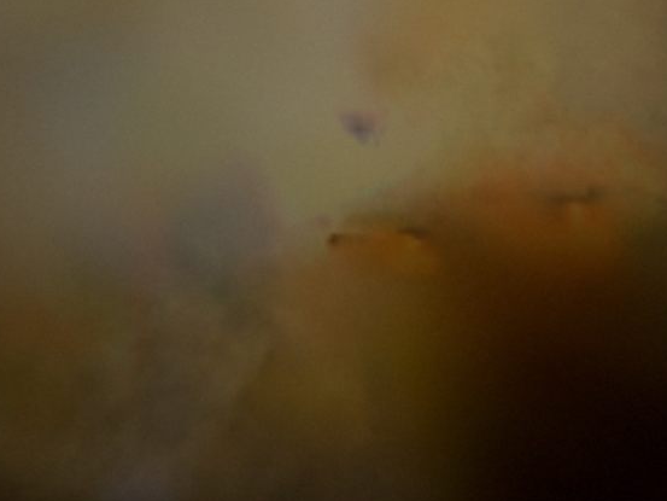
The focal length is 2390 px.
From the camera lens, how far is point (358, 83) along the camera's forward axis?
11.098ft

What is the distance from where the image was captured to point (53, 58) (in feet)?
11.505

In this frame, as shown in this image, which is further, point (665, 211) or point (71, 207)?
point (71, 207)

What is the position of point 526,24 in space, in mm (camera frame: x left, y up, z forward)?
(-265, 309, 3274)

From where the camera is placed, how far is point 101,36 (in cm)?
346.9

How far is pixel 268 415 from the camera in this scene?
365.2 centimetres

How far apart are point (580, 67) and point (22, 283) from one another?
962 millimetres

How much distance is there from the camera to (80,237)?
142.46 inches

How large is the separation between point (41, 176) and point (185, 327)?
31.5cm

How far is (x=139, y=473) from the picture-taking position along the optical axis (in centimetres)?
376.4

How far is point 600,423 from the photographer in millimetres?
3492

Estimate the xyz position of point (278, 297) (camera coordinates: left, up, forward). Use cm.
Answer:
(8.3, -7.0, 356.2)

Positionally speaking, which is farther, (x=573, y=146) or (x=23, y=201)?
(x=23, y=201)

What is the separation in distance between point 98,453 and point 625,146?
3.334ft

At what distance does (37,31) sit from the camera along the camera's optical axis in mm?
3496

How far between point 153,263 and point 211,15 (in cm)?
41.7

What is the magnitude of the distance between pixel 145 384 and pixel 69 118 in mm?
441

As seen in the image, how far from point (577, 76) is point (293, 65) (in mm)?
409

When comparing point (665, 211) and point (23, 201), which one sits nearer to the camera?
point (665, 211)

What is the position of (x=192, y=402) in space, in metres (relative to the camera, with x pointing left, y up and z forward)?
(0.217, -0.234, 3.681)

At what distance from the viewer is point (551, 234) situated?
339.2cm
